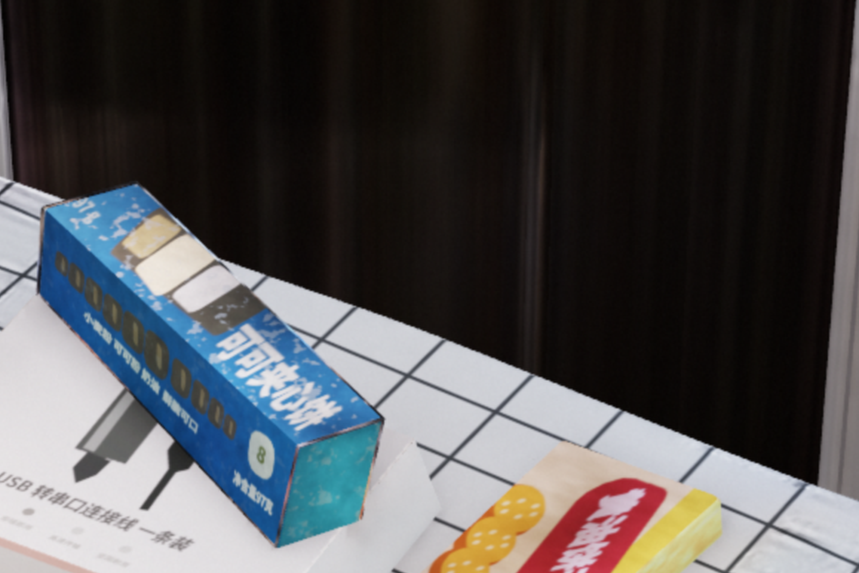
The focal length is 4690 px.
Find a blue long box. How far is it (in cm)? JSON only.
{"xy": [123, 250], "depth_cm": 210.6}
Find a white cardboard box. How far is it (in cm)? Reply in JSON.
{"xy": [174, 564], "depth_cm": 201.9}
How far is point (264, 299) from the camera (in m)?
2.230
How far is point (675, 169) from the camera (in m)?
2.589
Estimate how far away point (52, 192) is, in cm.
246.3
